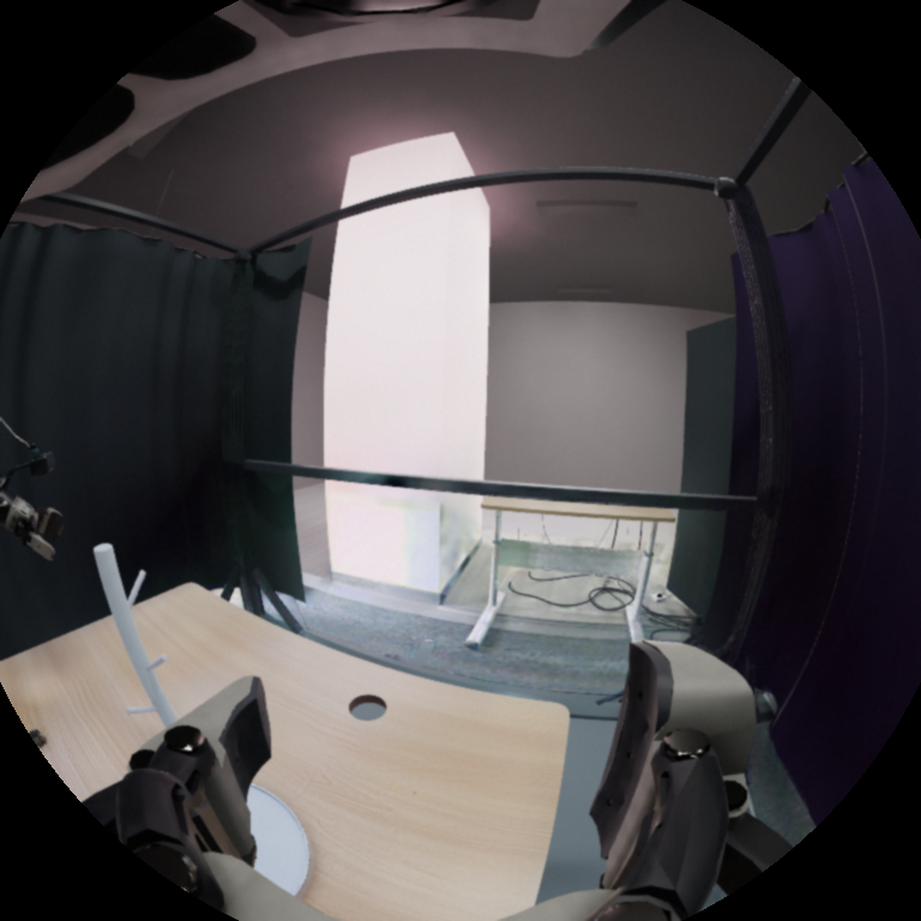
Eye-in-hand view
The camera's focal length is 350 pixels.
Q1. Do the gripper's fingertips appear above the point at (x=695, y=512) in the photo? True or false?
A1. False

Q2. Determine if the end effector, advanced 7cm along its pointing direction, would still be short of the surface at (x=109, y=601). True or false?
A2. True

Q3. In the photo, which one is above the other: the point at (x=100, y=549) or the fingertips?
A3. The point at (x=100, y=549)

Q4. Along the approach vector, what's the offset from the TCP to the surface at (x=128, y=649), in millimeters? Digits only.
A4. 113

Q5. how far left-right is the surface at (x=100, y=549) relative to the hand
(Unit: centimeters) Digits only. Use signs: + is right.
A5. -29.8

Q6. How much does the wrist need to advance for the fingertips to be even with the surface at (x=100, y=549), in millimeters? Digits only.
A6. 93

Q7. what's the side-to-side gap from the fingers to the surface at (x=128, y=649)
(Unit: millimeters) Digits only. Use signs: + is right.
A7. -301

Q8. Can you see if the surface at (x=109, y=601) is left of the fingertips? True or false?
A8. True

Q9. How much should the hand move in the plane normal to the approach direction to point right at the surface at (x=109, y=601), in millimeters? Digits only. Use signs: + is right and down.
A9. -302, 41

